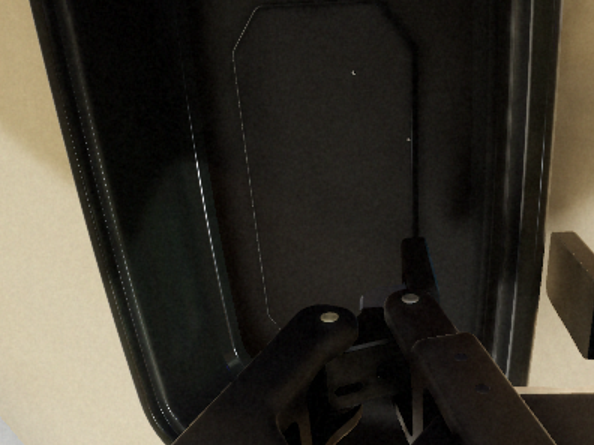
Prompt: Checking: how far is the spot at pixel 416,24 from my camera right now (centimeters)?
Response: about 17.0 centimeters

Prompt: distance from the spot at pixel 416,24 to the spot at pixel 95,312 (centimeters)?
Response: about 21.1 centimeters

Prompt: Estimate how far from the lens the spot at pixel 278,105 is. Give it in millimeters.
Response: about 197 millimeters

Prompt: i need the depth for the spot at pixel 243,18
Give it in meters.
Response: about 0.194 meters

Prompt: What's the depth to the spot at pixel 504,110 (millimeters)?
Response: about 144 millimeters

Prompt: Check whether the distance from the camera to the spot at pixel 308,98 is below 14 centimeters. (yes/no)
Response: no

